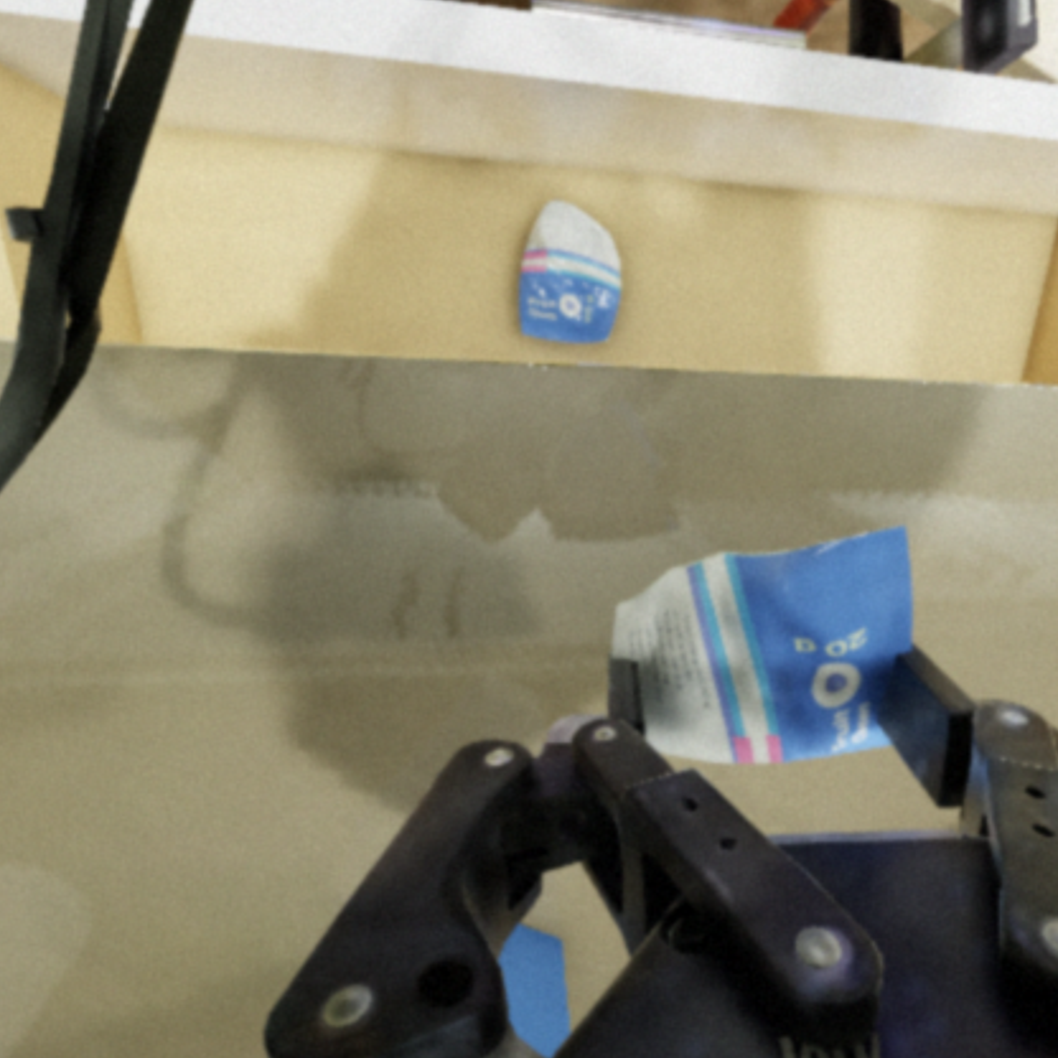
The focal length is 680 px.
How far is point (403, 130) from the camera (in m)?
0.317
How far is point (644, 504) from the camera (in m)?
0.262
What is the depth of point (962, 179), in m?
0.350
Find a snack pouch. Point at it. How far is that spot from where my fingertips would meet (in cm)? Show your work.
Where the fingertips would meet: pixel (754, 674), depth ≈ 17.2 cm
Snack pouch: pixel (573, 250), depth ≈ 37.0 cm
Ahead = object depth - fingertip depth = 37.0 - 17.2 = 19.8 cm
Right of the fingertips ≈ -6.0 cm
Down from the fingertips ≈ -20.7 cm
Straight-line distance = √(ahead² + right² + down²) = √(19.8² + (-6.0)² + (-20.7)²) = 29.3 cm
